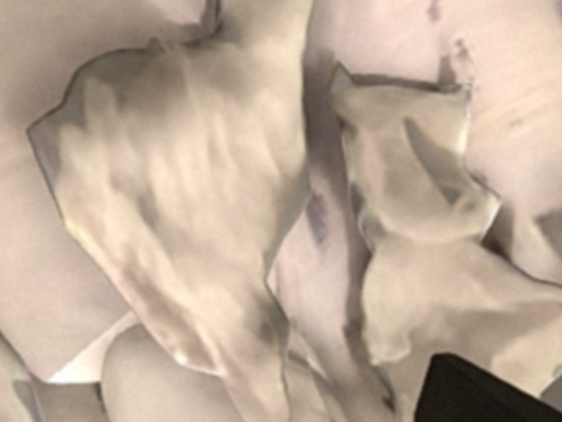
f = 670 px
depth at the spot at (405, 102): 17 cm
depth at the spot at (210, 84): 14 cm
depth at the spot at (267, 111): 16 cm
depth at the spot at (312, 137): 18 cm
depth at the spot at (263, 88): 16 cm
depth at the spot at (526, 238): 21 cm
